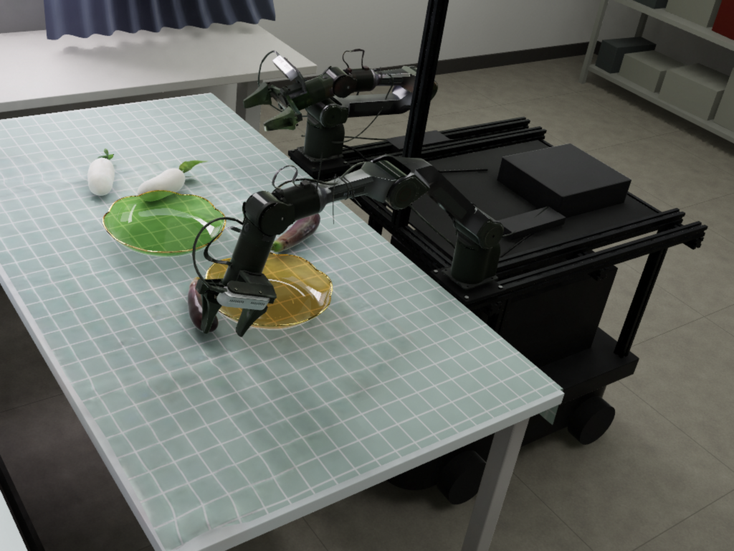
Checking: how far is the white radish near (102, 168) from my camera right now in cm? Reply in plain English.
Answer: Relative to the camera, the white radish near (102, 168) sits at a depth of 195 cm.
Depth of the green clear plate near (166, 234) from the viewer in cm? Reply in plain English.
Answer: The range from the camera to the green clear plate near (166, 234) is 185 cm.
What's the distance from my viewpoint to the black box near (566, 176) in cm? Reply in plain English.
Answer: The distance from the camera to the black box near (566, 176) is 228 cm.
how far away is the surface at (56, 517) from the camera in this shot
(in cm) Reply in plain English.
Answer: The surface at (56, 517) lies at roughly 214 cm from the camera.
